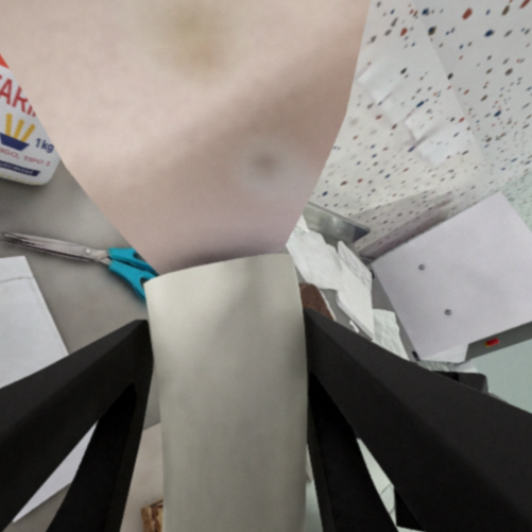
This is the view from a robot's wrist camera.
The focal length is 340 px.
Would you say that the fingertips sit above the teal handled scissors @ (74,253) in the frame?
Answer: No.
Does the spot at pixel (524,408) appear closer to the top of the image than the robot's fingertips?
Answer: No.
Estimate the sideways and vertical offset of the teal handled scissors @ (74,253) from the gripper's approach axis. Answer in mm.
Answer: In gripper coordinates, pointing the fingers straight at the teal handled scissors @ (74,253) calls for a shift of 201 mm left and 123 mm down.
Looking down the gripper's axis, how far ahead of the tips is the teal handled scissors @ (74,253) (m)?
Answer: 0.324 m ahead.
